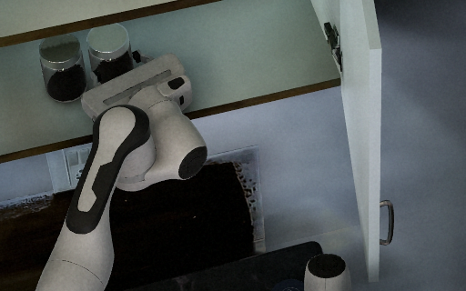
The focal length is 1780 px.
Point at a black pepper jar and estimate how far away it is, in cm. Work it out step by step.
Pixel: (70, 89)
Edge pixels: (44, 83), (86, 73)
Span in the image = sqrt((86 - 44)^2 + (83 - 73)^2) = 43 px
True span ≈ 8.0 cm
Depth = focal length * true span / span in the image = 1780 * 8.0 / 43 = 331.2 cm
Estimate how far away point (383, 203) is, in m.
3.006
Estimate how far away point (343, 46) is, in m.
3.210
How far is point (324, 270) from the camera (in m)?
3.225
